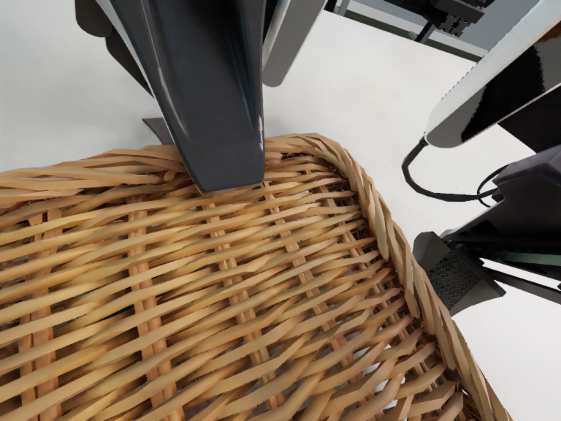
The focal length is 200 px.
The z-distance from the camera to the spot at (216, 220) is 6.9 centimetres.
The z-distance from the camera to the brown wicker basket at pixel (429, 343) is 7.2 centimetres.
The z-distance from the camera to the spot at (46, 47) is 17.9 centimetres.
The z-distance from the camera to the spot at (353, 294) is 7.1 centimetres.
